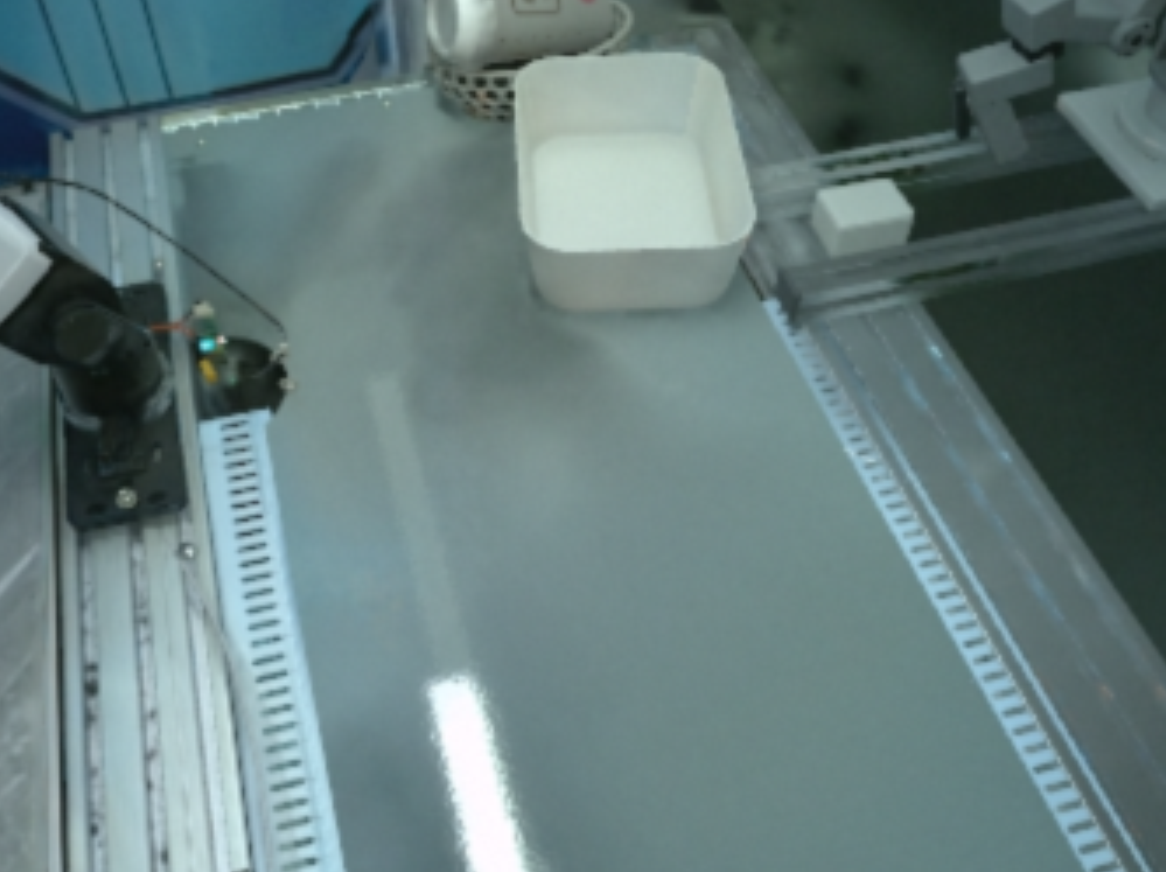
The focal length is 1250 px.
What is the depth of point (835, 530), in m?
0.753
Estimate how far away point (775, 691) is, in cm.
68.3
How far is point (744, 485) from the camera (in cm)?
77.6
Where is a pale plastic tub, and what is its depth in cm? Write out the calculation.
Pixel: (660, 155)
Endpoints: (518, 187), (745, 176)
Apparent size = sqrt((745 - 518)^2 + (187 - 176)^2) = 227 px
Actual size: about 16.2 cm
Distance = focal length * actual size / apparent size = 1250 * 16.2 / 227 = 89.2 cm
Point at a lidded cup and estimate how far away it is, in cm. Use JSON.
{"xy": [540, 22], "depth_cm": 94.8}
